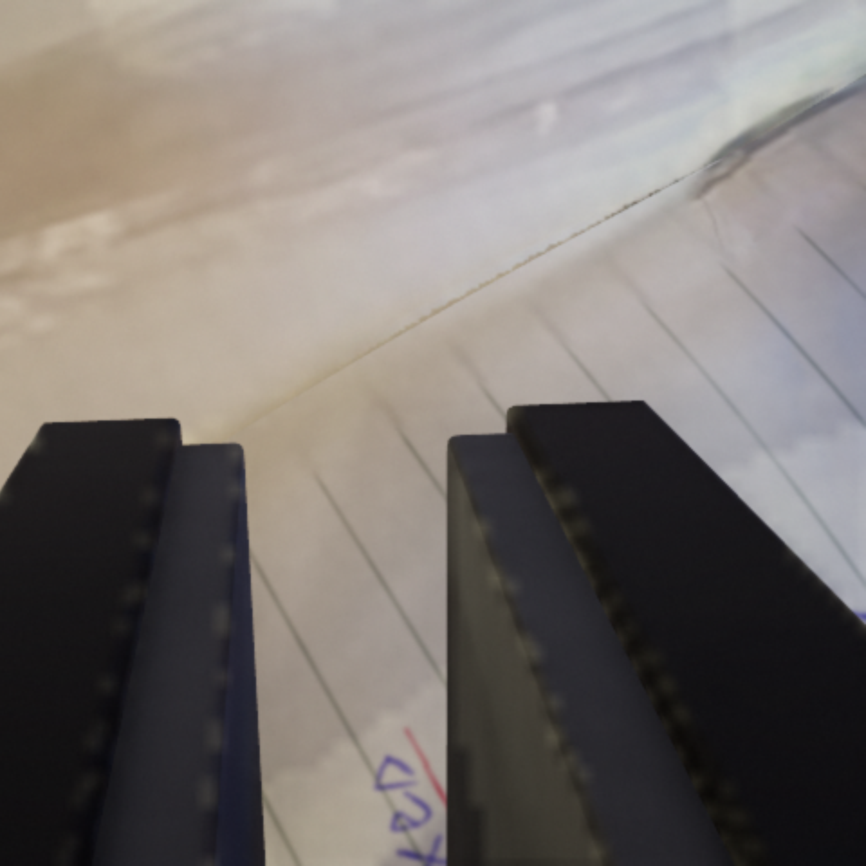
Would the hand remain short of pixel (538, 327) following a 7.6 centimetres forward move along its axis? No.
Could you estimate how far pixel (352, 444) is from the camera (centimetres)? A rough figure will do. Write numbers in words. Ten centimetres.
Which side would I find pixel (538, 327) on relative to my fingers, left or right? Right.
